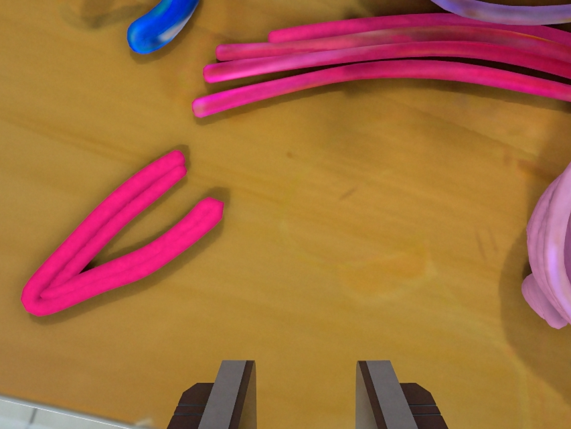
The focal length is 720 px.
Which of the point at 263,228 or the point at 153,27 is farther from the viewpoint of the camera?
the point at 263,228

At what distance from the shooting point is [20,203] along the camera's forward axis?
0.234 metres

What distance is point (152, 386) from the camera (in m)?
0.253

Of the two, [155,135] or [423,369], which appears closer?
[155,135]

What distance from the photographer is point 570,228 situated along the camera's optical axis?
0.257 m

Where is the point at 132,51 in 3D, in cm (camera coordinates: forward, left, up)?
(23.4, 5.0, 5.3)

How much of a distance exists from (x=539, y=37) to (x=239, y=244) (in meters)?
0.130

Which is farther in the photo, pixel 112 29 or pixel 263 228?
pixel 263 228

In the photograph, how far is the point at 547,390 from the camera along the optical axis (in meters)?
0.286

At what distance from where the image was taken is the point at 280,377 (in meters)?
0.262

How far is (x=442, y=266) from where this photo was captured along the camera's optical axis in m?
0.268

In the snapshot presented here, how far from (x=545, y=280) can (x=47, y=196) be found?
0.547ft

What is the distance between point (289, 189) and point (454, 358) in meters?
0.093

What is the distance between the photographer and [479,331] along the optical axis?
0.905 ft

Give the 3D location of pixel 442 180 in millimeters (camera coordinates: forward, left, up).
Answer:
(263, -57, 12)

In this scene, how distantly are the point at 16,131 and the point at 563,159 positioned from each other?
19.5 centimetres

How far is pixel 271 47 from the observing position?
237mm

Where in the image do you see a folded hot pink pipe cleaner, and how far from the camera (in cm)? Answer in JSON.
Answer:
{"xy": [55, 278], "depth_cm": 23.5}

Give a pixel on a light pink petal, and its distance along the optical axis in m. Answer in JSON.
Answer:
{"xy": [569, 210], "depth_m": 0.228}
